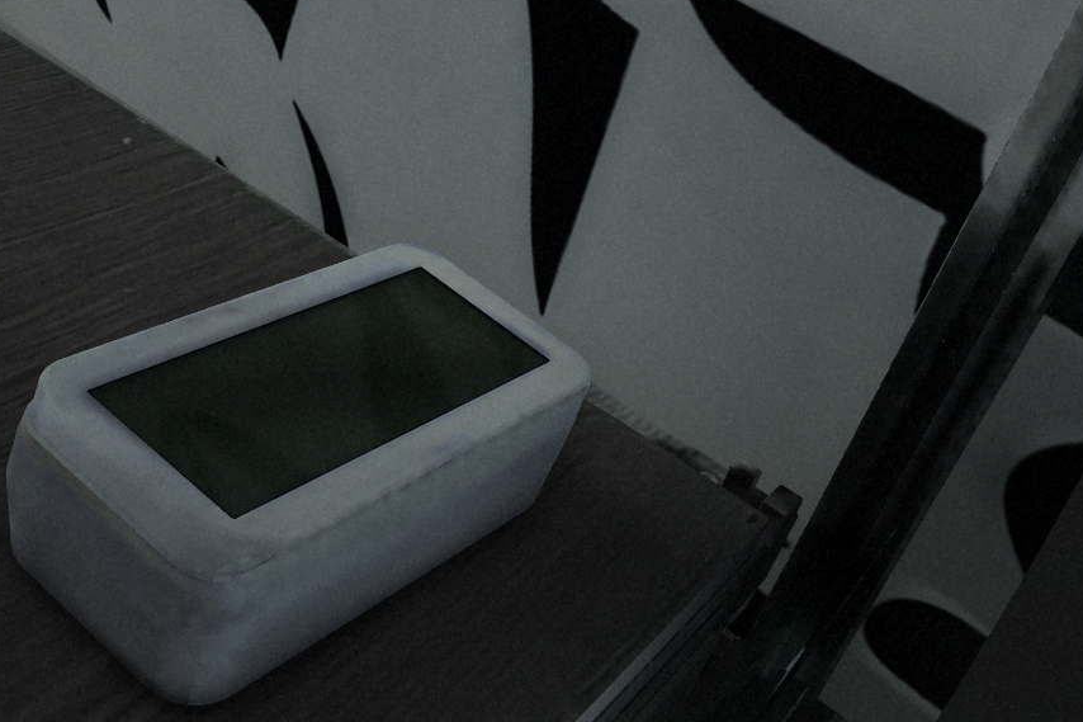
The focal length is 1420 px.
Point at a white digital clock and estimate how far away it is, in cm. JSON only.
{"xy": [358, 465], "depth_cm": 31.6}
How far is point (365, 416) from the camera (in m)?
0.333
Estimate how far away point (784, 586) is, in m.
0.477
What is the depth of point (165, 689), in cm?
30.4
